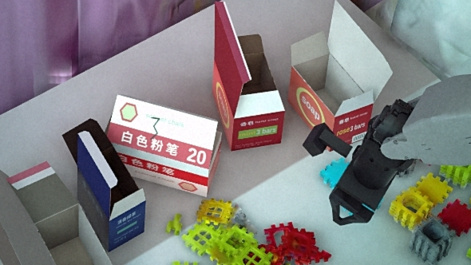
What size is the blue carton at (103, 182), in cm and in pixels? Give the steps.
True size ≈ 18.8 cm
Opposite edges: (72, 128), (135, 237)
Size in the image = √((135 - 72)² + (237 - 128)²) = 126 px
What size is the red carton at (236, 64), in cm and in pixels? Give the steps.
True size ≈ 23.9 cm
Opposite edges: (216, 1), (262, 145)
Size in the image = √((262 - 216)² + (145 - 1)²) = 151 px
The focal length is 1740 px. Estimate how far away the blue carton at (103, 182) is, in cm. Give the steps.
Distance = focal length × true size / size in the image = 1740 × 18.8 / 126 = 259.6 cm
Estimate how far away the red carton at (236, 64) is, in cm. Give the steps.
Distance = focal length × true size / size in the image = 1740 × 23.9 / 151 = 275.4 cm
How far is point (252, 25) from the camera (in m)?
2.93
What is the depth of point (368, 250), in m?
2.63
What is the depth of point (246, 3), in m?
2.96
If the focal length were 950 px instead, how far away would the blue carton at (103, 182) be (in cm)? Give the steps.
Distance = focal length × true size / size in the image = 950 × 18.8 / 126 = 141.7 cm
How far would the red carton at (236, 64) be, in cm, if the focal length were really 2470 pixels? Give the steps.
Distance = focal length × true size / size in the image = 2470 × 23.9 / 151 = 390.9 cm
